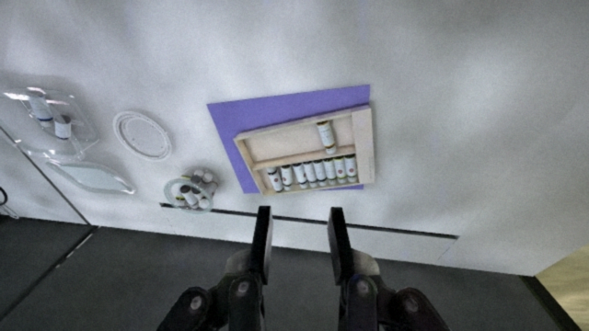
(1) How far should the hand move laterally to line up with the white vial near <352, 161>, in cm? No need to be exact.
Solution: 12 cm right
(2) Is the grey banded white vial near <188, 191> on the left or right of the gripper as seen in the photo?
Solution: Left
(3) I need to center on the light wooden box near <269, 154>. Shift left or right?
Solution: Left
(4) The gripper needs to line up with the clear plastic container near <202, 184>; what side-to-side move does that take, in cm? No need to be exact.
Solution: 23 cm left
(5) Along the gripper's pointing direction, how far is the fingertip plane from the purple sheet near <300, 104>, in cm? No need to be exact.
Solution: 30 cm
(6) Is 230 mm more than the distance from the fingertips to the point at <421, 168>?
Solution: Nope
